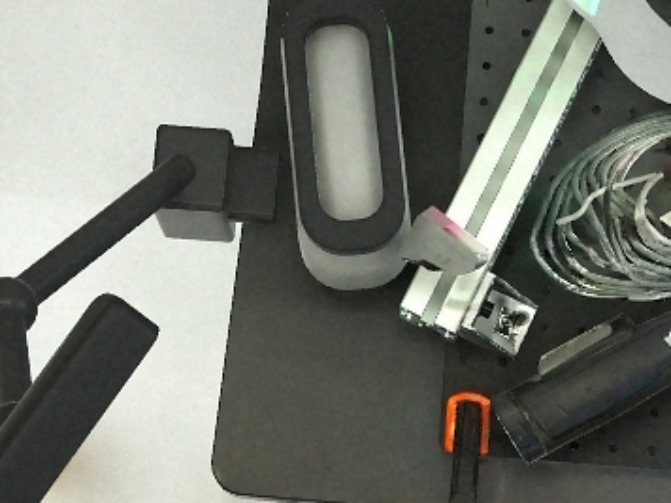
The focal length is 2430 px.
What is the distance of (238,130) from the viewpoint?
236.4cm

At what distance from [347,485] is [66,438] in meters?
0.334

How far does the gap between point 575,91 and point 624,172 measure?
0.063 meters

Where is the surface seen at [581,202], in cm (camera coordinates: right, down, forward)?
(16.1, -3.2, 158.9)

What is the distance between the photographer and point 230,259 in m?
2.338

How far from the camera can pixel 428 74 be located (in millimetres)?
1636

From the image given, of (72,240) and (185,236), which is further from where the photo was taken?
(185,236)

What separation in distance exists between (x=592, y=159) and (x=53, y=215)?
0.875 m

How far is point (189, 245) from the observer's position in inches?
92.18

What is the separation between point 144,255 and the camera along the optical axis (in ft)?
7.679

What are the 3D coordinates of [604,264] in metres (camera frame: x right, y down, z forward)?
(0.176, 0.009, 1.585)

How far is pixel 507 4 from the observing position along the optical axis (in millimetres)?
1632

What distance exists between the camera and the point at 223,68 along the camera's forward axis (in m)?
2.377

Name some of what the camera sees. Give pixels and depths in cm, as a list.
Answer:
- black cylinder (594, 390): 152.0 cm
- grey rounded block (345, 147): 152.8 cm

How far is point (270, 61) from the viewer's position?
1.642 metres
